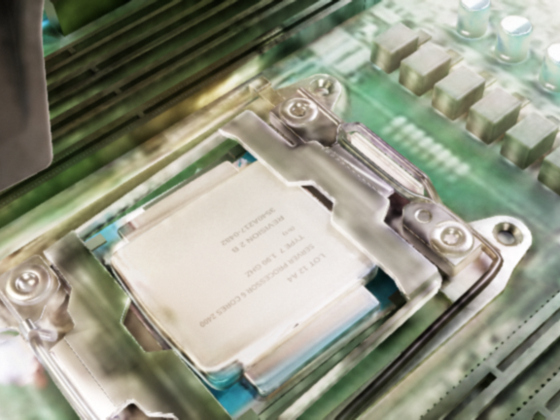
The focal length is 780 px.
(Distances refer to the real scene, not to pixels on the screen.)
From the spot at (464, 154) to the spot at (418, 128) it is 0.012 meters.
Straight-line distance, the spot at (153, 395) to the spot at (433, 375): 0.051 meters.
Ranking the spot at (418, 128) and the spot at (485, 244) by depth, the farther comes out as the spot at (418, 128).
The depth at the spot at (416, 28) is 0.203 meters.
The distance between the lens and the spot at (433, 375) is 0.144 meters.
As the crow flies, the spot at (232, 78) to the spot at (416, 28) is 0.052 meters.
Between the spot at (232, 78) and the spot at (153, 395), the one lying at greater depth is the spot at (232, 78).
